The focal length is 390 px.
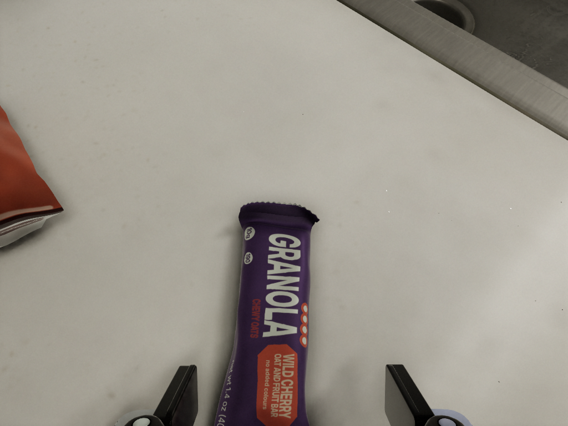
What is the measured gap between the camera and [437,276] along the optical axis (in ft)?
0.73

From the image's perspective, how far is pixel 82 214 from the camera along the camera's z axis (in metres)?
0.24

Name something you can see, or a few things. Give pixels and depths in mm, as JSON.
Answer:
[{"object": "purple snack bar", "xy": [261, 385], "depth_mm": 179}]

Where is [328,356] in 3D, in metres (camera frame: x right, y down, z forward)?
(0.023, 0.075, 0.202)

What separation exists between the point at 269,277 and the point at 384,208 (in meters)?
0.09

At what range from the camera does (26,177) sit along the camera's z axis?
221 millimetres

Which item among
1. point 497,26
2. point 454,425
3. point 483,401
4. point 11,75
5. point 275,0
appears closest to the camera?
point 454,425

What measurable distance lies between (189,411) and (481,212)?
0.20 meters

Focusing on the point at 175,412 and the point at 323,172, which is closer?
the point at 175,412

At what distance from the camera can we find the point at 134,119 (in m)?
0.27

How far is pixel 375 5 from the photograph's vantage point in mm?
326

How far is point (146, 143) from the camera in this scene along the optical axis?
10.37 inches

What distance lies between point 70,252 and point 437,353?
21.4 centimetres

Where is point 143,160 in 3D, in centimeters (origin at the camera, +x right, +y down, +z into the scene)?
(-9.3, -3.5, 25.7)

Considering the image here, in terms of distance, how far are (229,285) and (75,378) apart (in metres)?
0.09

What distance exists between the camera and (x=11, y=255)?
226 mm

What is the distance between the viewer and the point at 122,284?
0.22m

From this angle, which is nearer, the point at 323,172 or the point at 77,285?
the point at 77,285
